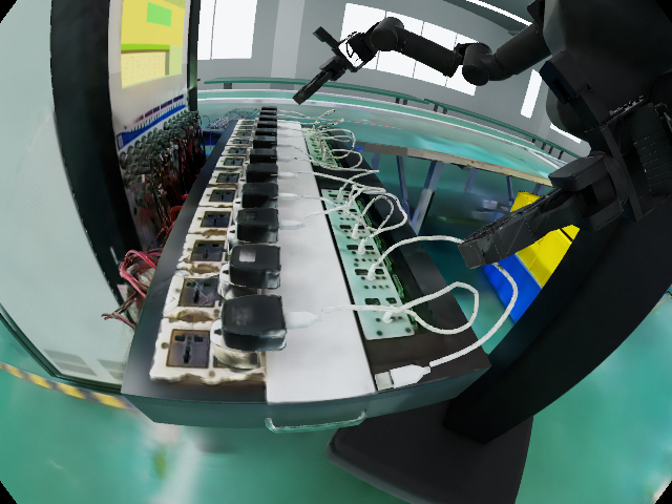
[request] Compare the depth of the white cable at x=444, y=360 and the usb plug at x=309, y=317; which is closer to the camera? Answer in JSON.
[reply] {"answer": "white cable"}
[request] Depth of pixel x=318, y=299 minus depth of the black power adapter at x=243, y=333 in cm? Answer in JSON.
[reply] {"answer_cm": 11.5}
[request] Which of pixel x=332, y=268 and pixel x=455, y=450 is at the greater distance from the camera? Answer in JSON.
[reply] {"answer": "pixel x=455, y=450"}
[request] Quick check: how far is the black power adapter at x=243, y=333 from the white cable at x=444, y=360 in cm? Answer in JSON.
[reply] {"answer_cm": 15.1}
